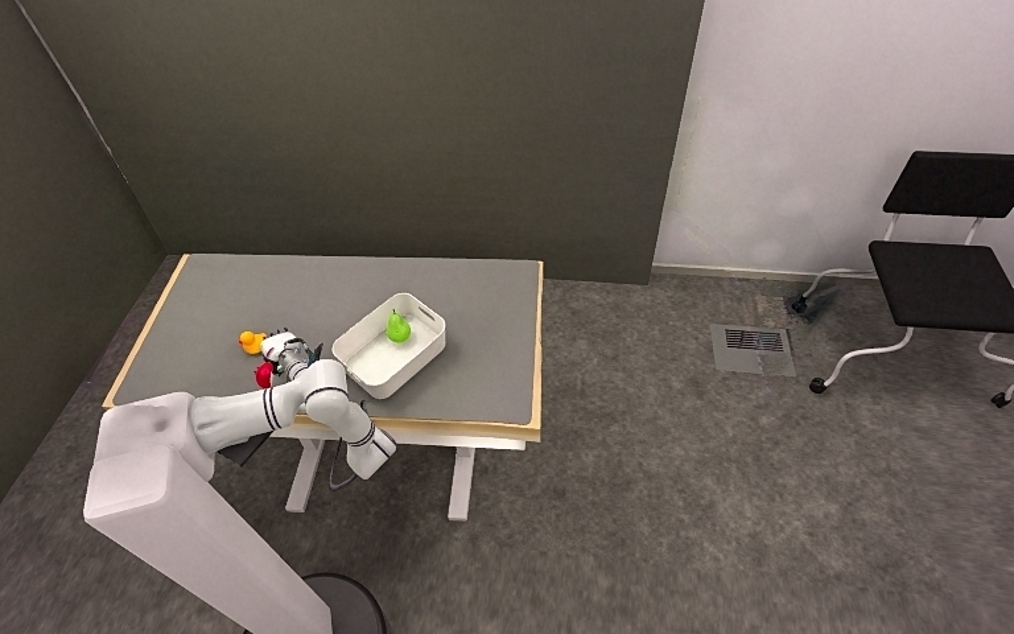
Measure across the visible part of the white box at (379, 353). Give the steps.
Real span ≈ 29.7 cm
Edge pixels: (352, 377), (431, 309)
Span in pixels = √((431 − 352)² + (377 − 309)²) = 104 px
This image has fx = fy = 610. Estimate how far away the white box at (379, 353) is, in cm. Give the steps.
Distance from the camera = focal length × real span ÷ span in pixels = 610 × 29.7 ÷ 104 = 174.2 cm
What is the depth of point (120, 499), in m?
1.00
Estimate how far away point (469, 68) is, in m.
2.21
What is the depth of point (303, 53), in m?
2.25
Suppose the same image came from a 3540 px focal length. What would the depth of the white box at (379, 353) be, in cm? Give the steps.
Distance from the camera = focal length × real span ÷ span in pixels = 3540 × 29.7 ÷ 104 = 1010.9 cm
